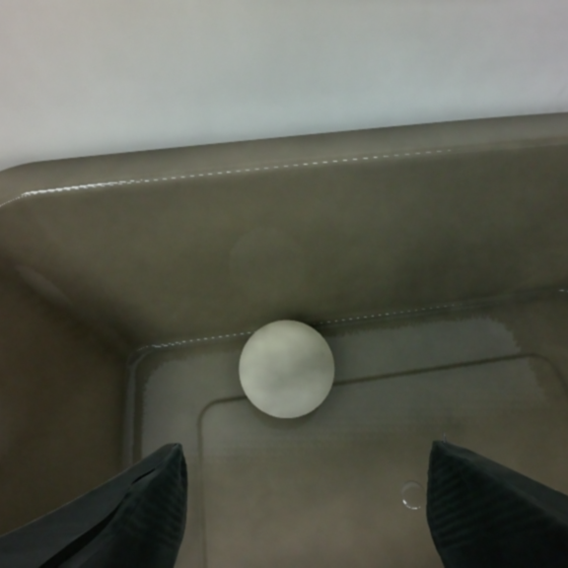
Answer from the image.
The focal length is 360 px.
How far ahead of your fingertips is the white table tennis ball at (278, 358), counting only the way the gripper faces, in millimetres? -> Still 48 mm.
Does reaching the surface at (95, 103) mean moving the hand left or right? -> The surface at (95, 103)? left.
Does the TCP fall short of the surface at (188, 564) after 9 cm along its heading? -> No
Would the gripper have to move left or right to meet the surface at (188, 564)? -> Left, judging by the image.
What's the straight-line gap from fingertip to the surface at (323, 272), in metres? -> The gap is 0.089 m.
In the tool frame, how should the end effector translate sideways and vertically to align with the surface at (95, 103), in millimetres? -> Move 61 mm to the left and 98 mm up.
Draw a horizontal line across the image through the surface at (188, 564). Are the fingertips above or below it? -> The fingertips appear above the surface at (188, 564) in the image.
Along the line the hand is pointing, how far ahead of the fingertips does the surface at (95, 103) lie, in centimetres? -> About 2.0 cm.
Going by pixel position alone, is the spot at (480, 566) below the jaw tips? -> Yes.
